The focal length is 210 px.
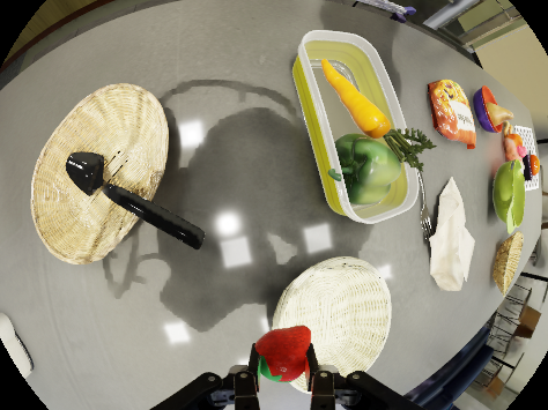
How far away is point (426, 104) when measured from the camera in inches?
12.04

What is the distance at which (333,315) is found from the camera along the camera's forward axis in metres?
0.270

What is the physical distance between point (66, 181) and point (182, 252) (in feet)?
0.642

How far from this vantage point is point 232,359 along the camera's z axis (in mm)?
248

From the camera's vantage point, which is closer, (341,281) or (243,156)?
(243,156)

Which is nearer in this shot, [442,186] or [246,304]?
[246,304]

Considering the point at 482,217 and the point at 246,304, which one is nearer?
the point at 246,304

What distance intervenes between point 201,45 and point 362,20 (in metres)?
0.310

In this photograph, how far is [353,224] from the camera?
276mm

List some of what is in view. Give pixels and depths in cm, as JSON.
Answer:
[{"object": "black spoon", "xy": [86, 177], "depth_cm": 19.3}, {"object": "napkin", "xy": [458, 261], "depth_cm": 30.1}, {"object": "orange noodle packet", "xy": [454, 113], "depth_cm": 28.0}, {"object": "green bell pepper", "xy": [377, 165], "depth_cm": 19.1}, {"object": "wicker basket", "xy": [106, 126], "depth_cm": 19.4}, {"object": "red strawberry", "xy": [291, 360], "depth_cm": 11.5}]

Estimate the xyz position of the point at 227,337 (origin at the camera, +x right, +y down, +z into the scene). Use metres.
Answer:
(-0.064, 0.181, 0.246)

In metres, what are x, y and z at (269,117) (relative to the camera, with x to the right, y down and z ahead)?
(-0.005, -0.109, 0.249)

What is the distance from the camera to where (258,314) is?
25.4 centimetres

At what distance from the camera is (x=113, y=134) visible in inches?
8.12

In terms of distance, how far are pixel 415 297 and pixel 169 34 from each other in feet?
1.996

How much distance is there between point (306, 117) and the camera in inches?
9.48

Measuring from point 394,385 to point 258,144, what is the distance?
1.986 ft

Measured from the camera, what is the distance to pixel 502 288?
328 mm
